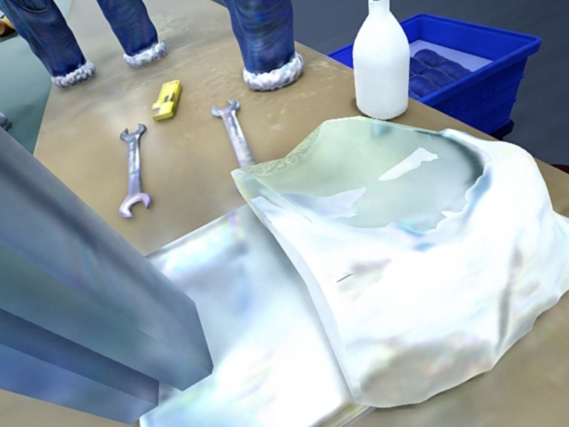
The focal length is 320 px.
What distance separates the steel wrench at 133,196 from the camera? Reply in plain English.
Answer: 28 cm.
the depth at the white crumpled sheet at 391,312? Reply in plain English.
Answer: Estimated at 11 cm.
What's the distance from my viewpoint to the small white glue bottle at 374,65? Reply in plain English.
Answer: 25 cm, roughly.
